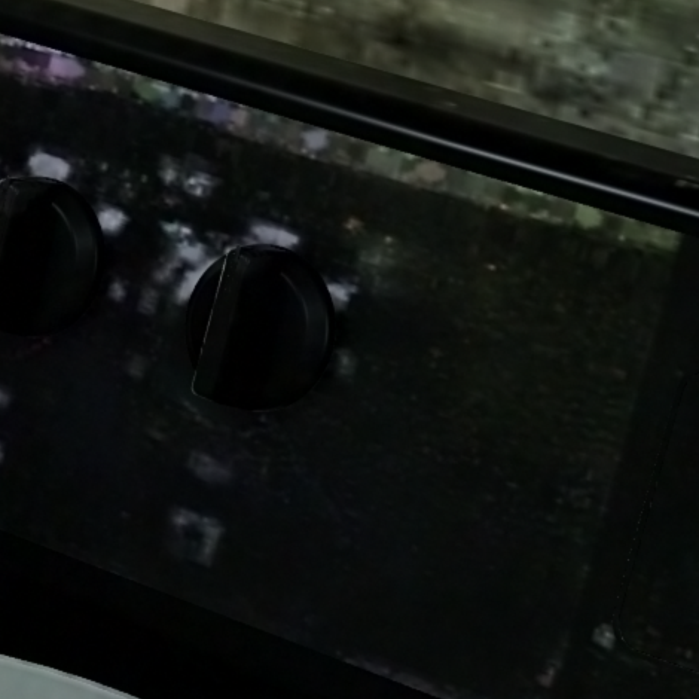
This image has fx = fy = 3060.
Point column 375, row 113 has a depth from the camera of 79.9 cm.
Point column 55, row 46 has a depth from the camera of 84.2 cm.
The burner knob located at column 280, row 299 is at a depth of 79.7 cm.
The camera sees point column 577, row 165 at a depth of 77.4 cm.
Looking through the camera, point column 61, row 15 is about 84.4 cm away.
